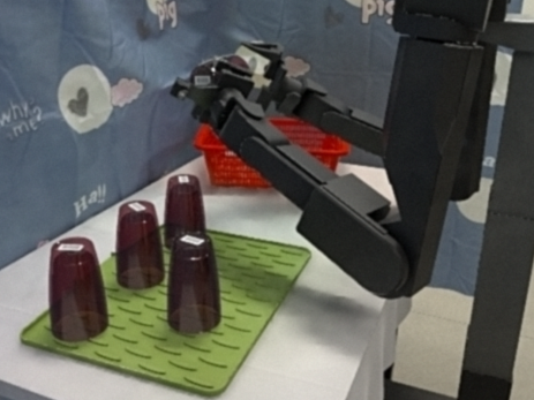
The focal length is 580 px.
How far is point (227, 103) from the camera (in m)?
0.933
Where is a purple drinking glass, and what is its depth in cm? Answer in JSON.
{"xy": [82, 293], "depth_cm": 74.9}
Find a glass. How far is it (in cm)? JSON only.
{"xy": [193, 287], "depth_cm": 76.6}
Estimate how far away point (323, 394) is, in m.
0.687
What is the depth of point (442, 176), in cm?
70.9
